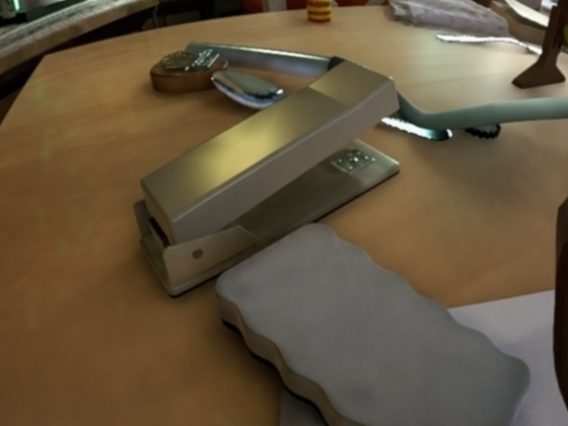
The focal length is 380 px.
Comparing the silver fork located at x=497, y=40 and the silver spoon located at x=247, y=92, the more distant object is the silver fork.
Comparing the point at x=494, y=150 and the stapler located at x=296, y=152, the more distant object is the point at x=494, y=150.
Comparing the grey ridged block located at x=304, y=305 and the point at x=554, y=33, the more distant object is the point at x=554, y=33.
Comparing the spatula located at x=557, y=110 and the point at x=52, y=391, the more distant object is the spatula located at x=557, y=110.
